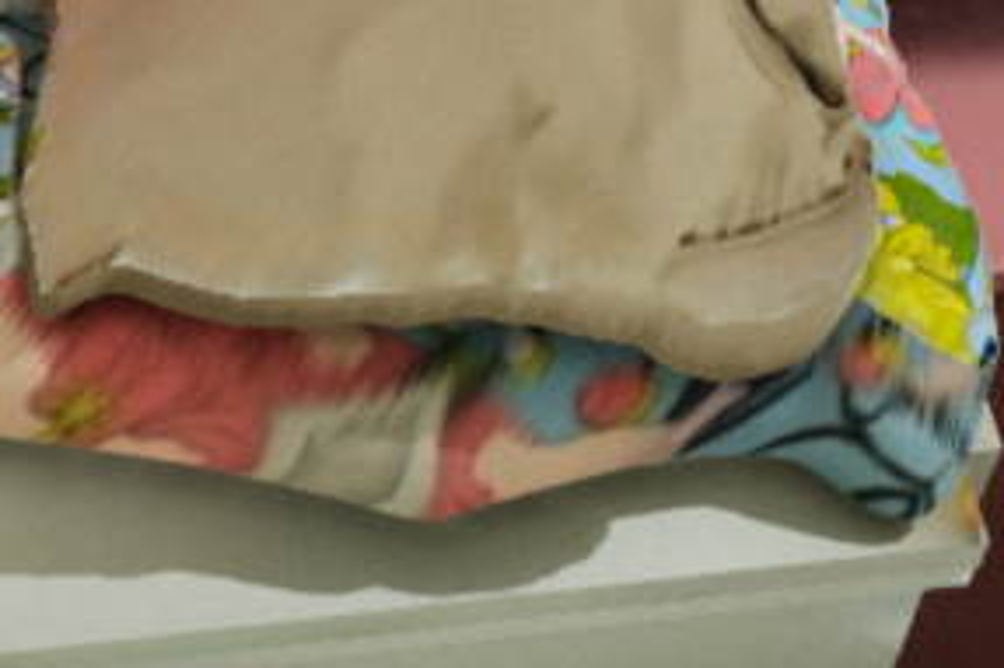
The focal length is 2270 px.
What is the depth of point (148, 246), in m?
0.616
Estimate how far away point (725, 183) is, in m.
0.633
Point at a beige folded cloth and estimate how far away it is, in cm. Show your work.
Position in the image: (495, 148)
Opposite edges: (42, 13), (849, 84)
Span in pixels = sqrt((849 - 42)^2 + (84 - 13)^2) = 810 px
True span: about 24.5 cm
Depth = focal length * true span / span in pixels = 2270 * 24.5 / 810 = 68.7 cm
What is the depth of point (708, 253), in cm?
61.9
